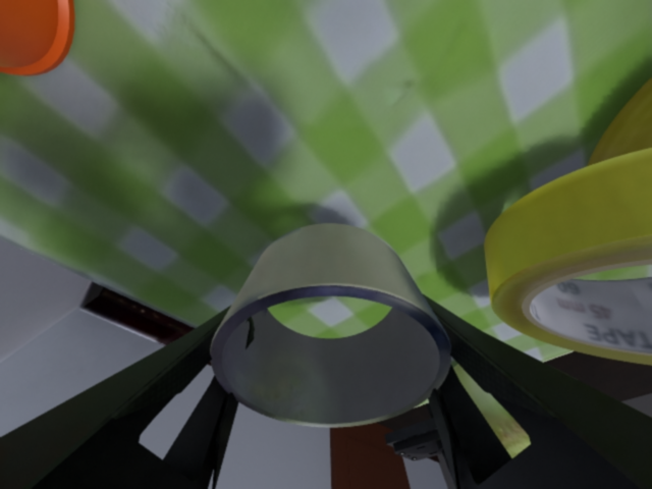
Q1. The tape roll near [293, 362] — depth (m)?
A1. Approximately 0.106 metres.

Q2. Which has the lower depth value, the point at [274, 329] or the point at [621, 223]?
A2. The point at [621, 223], it seems.

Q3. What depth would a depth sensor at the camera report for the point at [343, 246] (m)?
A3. About 0.069 metres from the camera.

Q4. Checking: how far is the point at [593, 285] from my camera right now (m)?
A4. That's 0.123 metres.

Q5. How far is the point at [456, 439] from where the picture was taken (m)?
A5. I'd estimate 0.064 metres.

